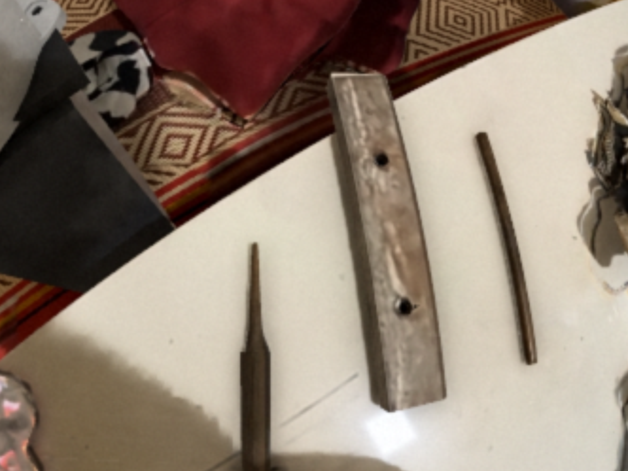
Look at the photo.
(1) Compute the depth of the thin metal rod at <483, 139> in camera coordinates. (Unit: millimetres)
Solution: 222 millimetres
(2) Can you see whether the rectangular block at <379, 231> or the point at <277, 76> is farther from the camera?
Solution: The point at <277, 76>
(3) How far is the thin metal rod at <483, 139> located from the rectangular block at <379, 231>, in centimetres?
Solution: 8.9 centimetres
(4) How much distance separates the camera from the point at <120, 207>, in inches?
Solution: 13.8 inches
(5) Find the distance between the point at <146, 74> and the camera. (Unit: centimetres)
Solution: 55.8 centimetres
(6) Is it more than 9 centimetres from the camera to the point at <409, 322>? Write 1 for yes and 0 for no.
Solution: 1
